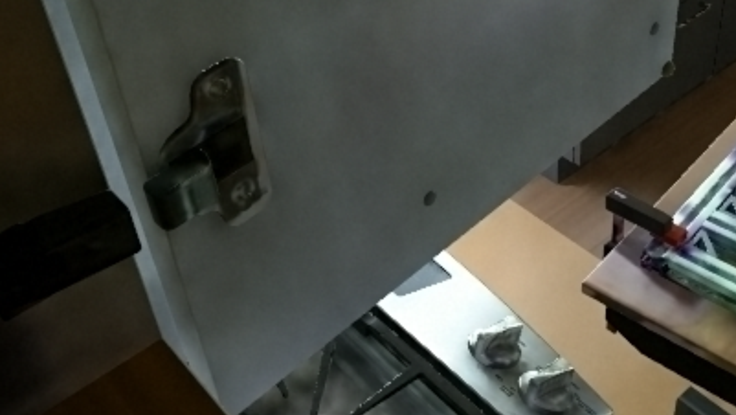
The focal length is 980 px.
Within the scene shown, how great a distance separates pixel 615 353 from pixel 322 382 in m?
1.290

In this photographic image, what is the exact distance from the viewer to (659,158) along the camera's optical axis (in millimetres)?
2531

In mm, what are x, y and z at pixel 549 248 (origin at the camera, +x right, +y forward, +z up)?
(428, 2343, -95)

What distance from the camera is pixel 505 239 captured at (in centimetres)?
237.8

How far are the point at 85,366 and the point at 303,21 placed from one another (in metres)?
0.138

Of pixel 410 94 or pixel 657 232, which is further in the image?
pixel 657 232

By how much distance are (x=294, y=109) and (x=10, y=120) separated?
0.098 meters

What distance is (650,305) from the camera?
4.106 feet

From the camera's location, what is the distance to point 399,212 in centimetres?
40.2

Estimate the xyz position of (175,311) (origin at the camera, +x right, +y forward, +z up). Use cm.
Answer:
(-7.0, 35.6, -3.7)

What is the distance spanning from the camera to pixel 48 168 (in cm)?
28.3

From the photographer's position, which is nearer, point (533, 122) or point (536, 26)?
point (536, 26)

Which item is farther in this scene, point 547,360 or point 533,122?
point 547,360

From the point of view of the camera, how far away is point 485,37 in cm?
38.8

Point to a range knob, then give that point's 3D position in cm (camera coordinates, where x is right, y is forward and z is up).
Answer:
[549,382], at (16.9, 93.6, -16.2)

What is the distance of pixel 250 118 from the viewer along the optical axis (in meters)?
0.314

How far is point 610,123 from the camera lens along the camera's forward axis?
2.372 m

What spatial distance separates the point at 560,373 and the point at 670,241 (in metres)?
0.398
